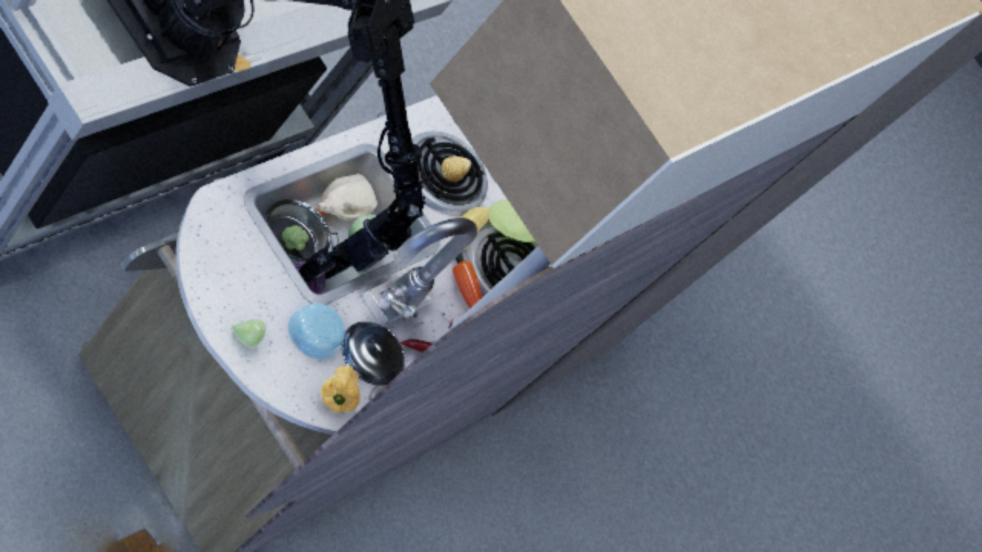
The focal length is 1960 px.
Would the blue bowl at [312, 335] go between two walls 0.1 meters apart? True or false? True
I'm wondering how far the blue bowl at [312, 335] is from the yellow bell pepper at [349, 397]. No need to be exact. 0.1 meters
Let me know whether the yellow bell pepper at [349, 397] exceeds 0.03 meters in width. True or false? True
